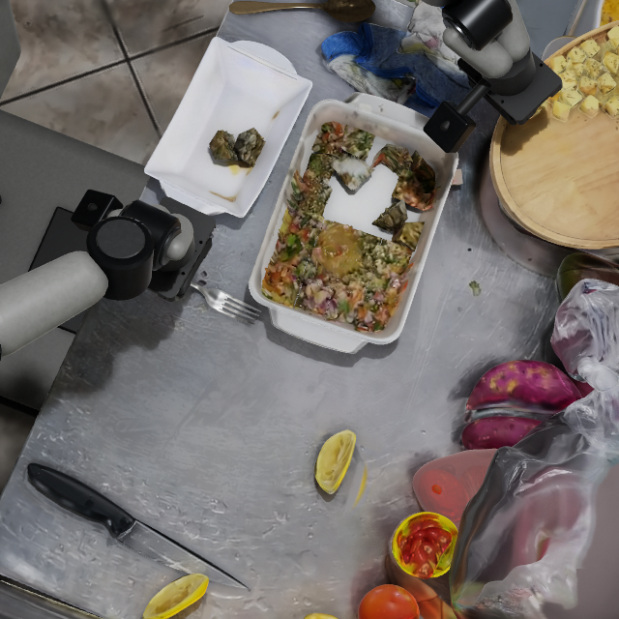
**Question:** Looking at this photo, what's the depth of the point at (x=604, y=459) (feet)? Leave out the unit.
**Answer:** 5.0

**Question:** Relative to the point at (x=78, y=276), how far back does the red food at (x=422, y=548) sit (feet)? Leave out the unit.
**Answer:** 0.8

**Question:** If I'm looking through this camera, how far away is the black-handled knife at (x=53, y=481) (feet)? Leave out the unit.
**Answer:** 5.3

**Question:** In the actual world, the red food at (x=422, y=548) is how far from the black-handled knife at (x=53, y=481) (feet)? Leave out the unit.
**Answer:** 1.4

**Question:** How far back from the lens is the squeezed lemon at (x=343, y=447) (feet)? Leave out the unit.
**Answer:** 5.4

